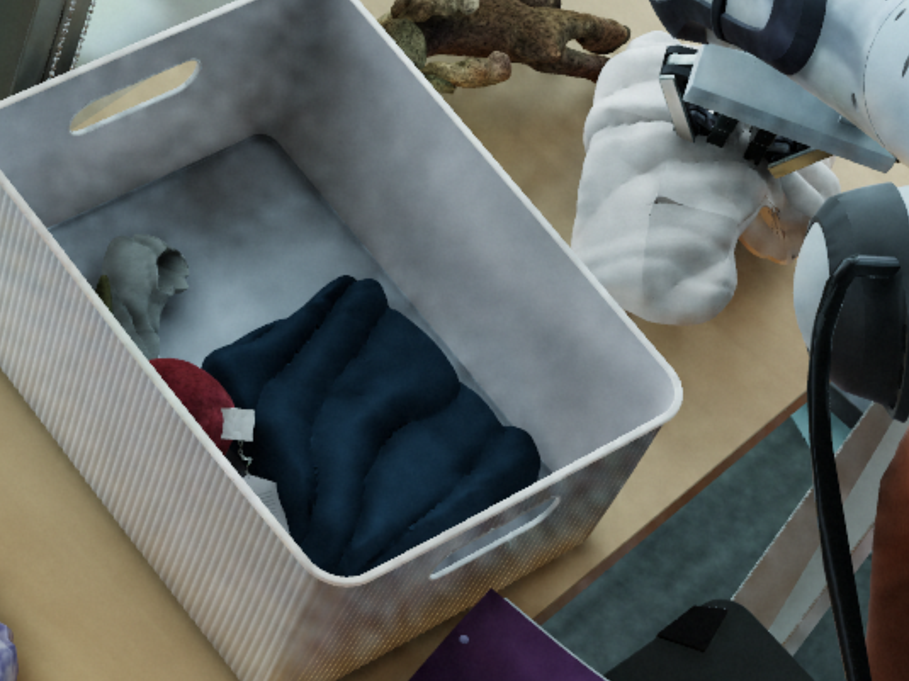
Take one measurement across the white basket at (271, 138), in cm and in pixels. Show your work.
True size ~ 40.9 cm
Opposite edges: (96, 59), (504, 587)
Apparent size = sqrt((504 - 96)**2 + (587 - 59)**2) = 667 px
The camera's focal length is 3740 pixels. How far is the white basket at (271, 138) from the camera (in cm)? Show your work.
Depth = focal length * true size / apparent size = 3740 * 40.9 / 667 = 229.3 cm
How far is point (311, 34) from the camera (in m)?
2.40
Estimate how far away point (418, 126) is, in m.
2.35
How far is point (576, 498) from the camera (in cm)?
226.1
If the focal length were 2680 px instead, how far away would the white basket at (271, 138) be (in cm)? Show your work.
Depth = focal length * true size / apparent size = 2680 * 40.9 / 667 = 164.3 cm
